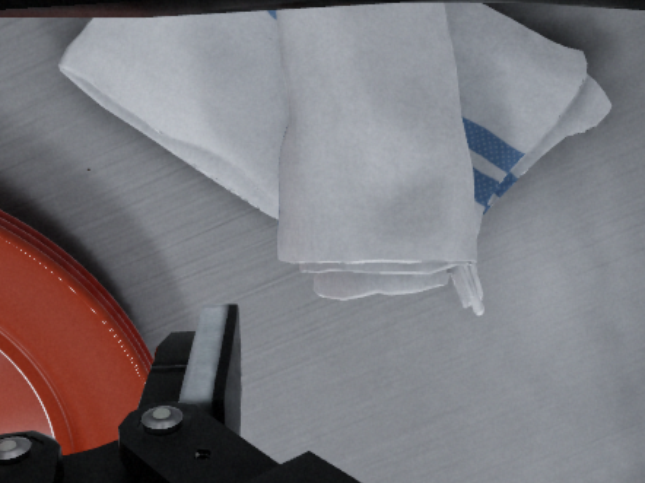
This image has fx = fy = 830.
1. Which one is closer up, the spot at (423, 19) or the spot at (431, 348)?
spot at (423, 19)
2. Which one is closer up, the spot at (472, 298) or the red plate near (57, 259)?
spot at (472, 298)
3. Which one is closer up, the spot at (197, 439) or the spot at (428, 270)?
spot at (197, 439)
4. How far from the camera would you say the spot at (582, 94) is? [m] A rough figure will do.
0.31
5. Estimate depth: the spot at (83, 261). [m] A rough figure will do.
0.35
